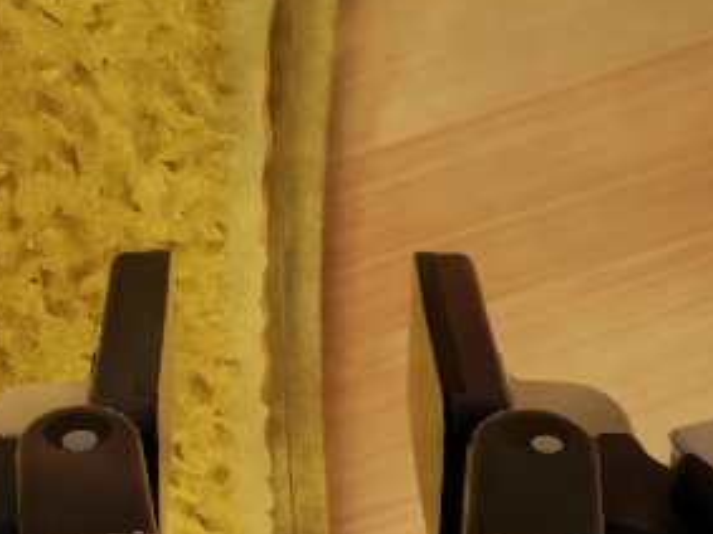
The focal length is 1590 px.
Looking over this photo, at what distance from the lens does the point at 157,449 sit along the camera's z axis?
6.23 inches

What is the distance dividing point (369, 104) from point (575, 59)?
0.104ft

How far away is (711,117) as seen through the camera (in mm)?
248

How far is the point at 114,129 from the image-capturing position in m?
0.23

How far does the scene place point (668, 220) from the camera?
0.835 feet

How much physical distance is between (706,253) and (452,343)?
3.88 inches

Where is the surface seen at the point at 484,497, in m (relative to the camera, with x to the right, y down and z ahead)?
(0.011, 0.020, 0.142)

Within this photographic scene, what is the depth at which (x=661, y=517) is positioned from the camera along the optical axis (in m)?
0.15

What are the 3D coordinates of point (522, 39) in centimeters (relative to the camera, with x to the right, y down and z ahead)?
(2.5, -3.4, 24.1)

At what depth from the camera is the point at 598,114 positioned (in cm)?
24.7

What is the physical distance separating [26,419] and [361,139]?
0.10 meters

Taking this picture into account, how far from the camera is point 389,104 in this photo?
0.24 meters

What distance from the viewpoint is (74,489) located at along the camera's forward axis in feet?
0.46

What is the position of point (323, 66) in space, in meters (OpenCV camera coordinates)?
(-0.005, -0.030, 0.235)

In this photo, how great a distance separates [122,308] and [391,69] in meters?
0.08

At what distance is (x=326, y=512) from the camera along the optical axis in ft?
0.87
